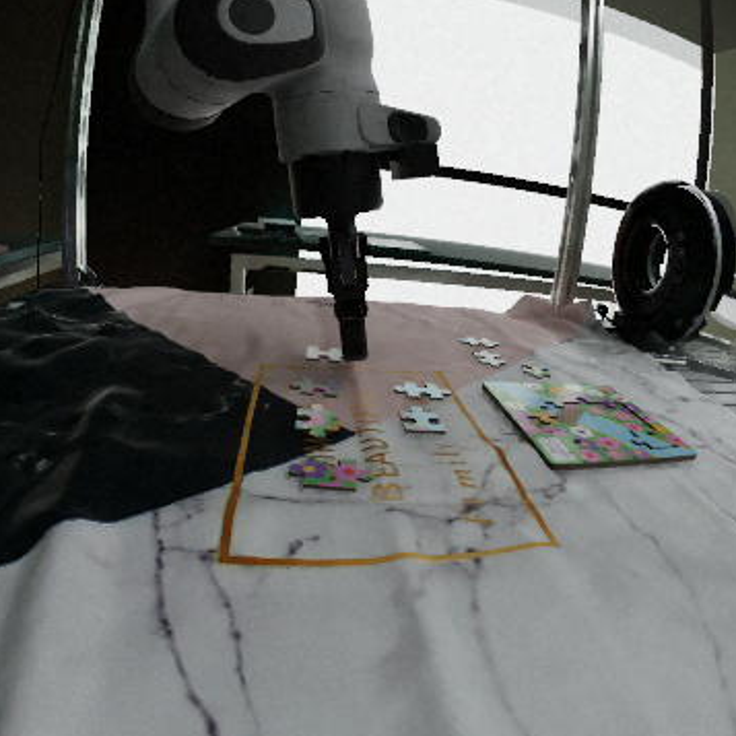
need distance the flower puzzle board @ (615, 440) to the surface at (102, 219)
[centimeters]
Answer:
210.2 cm
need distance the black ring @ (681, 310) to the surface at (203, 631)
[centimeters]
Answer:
65.2 cm
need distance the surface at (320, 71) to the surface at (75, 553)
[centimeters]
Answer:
33.8 cm
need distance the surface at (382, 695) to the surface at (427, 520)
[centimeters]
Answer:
11.2 cm
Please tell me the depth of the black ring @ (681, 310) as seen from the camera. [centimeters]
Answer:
55.7 cm
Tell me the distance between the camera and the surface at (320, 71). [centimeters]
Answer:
30.4 cm
